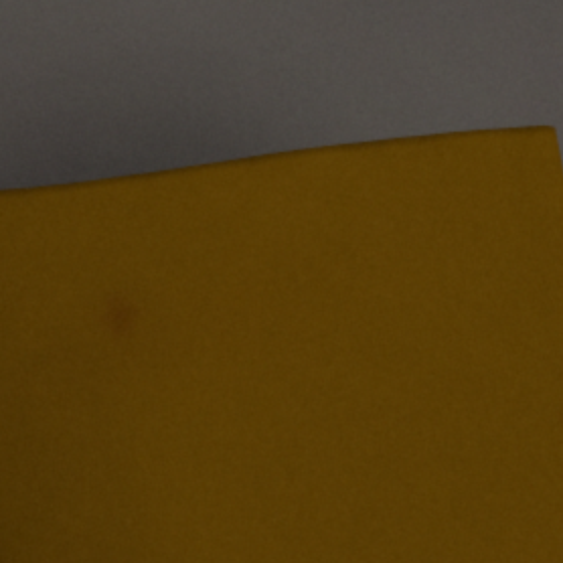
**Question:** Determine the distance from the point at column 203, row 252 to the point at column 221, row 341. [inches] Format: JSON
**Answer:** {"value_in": 0.4}

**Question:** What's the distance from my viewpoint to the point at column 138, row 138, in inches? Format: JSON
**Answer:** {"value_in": 9.5}

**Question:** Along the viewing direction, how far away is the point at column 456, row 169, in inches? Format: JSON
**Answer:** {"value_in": 4.9}

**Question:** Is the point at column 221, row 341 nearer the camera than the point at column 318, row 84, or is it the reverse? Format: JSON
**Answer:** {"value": "point at column 221, row 341"}

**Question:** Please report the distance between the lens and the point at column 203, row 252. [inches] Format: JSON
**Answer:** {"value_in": 4.8}

